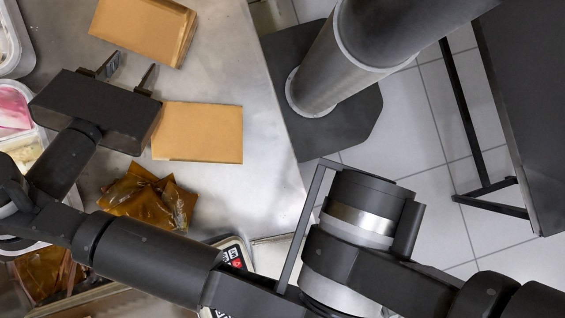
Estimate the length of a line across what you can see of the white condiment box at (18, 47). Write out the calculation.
Actual span ≈ 11.6 cm
Edges: (18, 7), (18, 78)
Apparent span = 78 - 7 = 71 px
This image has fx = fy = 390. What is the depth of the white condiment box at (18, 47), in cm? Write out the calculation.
Depth = focal length * actual span / apparent span = 390 * 11.6 / 71 = 63.7 cm
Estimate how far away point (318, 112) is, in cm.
150.5
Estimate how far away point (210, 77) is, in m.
0.670
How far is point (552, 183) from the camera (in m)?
1.080
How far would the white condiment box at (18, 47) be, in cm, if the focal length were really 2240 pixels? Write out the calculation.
Depth = focal length * actual span / apparent span = 2240 * 11.6 / 71 = 366.0 cm
